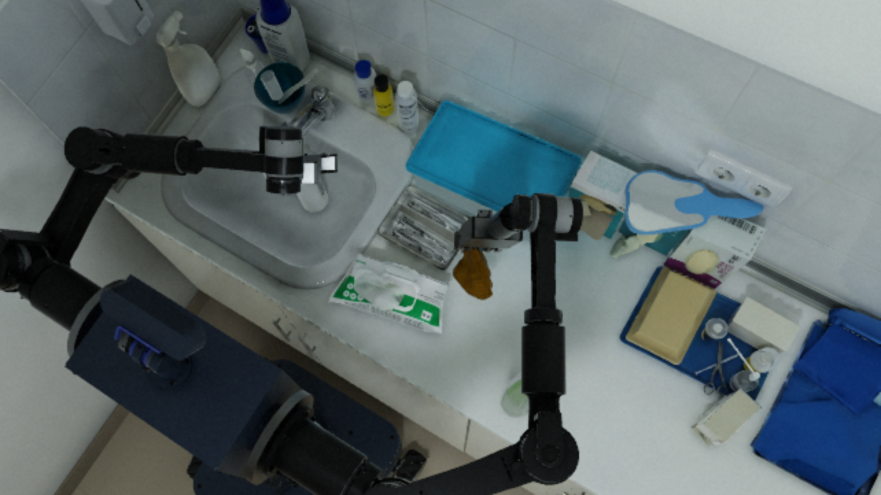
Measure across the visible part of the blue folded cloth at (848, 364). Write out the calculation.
Real size: about 13.6 cm
Edge pixels: (827, 392), (867, 340)
Size in pixels = sqrt((867 - 827)^2 + (392 - 340)^2) = 66 px
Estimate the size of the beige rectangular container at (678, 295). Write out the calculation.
Real size: about 17.6 cm
Edge pixels: (652, 352), (690, 278)
Size in pixels = sqrt((690 - 652)^2 + (352 - 278)^2) = 83 px
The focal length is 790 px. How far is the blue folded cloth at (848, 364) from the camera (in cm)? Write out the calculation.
Depth = focal length * real size / size in pixels = 790 * 13.6 / 66 = 162.8 cm
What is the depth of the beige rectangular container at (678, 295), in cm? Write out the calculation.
Depth = focal length * real size / size in pixels = 790 * 17.6 / 83 = 167.5 cm
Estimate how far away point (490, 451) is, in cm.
205.5
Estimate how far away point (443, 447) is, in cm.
257.1
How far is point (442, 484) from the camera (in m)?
1.129
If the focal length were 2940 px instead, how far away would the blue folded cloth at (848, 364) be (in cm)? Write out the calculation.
Depth = focal length * real size / size in pixels = 2940 * 13.6 / 66 = 605.8 cm
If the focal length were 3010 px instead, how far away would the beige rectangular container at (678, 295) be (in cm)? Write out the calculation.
Depth = focal length * real size / size in pixels = 3010 * 17.6 / 83 = 638.3 cm
